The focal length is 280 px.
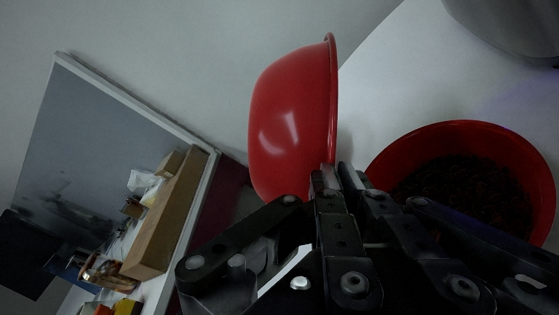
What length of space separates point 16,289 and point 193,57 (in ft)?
4.382

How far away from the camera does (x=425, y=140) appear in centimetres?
29.1

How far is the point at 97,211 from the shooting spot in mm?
1603

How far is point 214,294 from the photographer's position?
0.079 m

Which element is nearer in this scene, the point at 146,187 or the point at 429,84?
the point at 429,84

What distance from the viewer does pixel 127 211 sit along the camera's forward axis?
1365 millimetres

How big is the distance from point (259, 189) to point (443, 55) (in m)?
0.366

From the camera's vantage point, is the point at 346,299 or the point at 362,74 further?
the point at 362,74

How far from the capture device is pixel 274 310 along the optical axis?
6.9 centimetres

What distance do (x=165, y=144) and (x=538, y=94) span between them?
106.6 cm

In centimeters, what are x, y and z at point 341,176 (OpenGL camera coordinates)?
(3.5, -1.1, -15.6)

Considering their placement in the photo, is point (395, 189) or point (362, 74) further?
point (362, 74)

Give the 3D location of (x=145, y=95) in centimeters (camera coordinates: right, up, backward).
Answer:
(-46.4, 21.4, -96.2)

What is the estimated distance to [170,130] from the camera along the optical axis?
1013 mm

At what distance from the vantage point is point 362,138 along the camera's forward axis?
44.3cm

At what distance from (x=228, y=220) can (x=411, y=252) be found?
968 mm

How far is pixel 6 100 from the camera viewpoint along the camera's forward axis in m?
1.068
